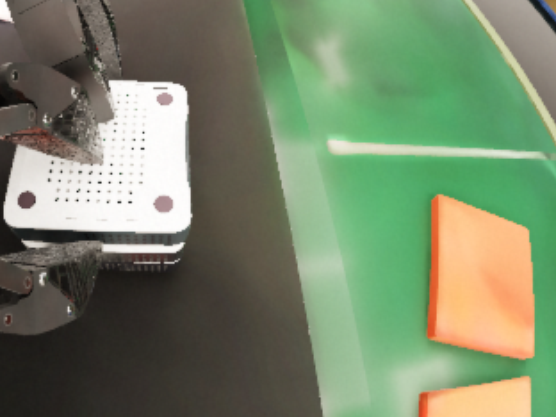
Query: what depth is the white perforated square @ [166, 120] at
Round it. Say it as you would aloud.
Result: eight inches
Query: Length of the straight line joining the white perforated square @ [166, 120] and the spot at pixel [318, 34]? Round it. Say it as you would aloud.
Result: eleven inches
Query: Give the depth of the spot at pixel [150, 164] relative to the camera. Round it. Say it as you would aloud.
Result: eight inches
Query: Quick one: depth of the spot at pixel [318, 34]? Round it. Say it as you would aloud.
Result: seventeen inches
Query: The spot at pixel [212, 209]: more than 30 inches from the lens or not?
Result: no
Query: What's the camera depth reading for the spot at pixel [423, 63]? Round it. Say it as you would aloud.
Result: eighteen inches
Query: Give the depth of the spot at pixel [266, 289] relative to the camera. Round it. Say it as you would aloud.
Result: eleven inches
Query: How far away does the spot at pixel [166, 134] sit from the point where this was shot? Round it. Say it as you would aloud.
Result: eight inches
